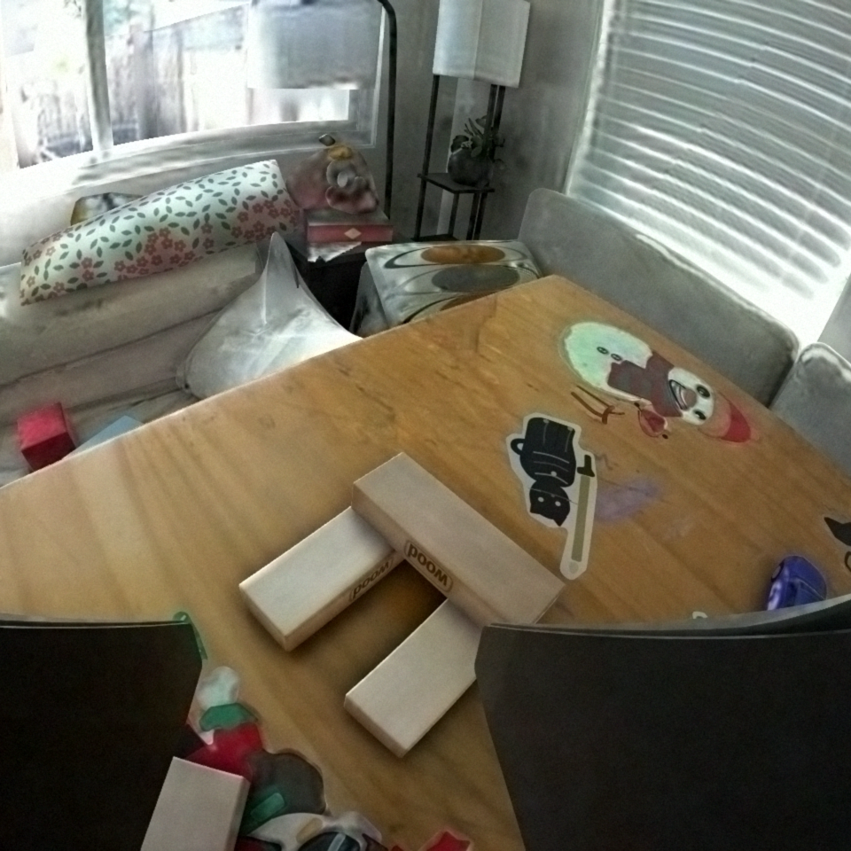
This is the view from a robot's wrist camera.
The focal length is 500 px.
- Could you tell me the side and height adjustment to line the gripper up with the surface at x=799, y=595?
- 188 millimetres to the right; 50 millimetres down
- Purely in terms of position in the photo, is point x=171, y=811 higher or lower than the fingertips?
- Lower
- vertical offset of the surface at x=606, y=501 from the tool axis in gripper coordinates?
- 41 millimetres down
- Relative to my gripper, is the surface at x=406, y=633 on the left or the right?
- Right
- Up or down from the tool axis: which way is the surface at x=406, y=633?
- Down
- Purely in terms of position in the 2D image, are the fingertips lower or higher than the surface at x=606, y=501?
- Lower
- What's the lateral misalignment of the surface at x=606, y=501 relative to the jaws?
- 119 millimetres to the right
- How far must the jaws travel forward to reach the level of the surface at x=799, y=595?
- 41 millimetres
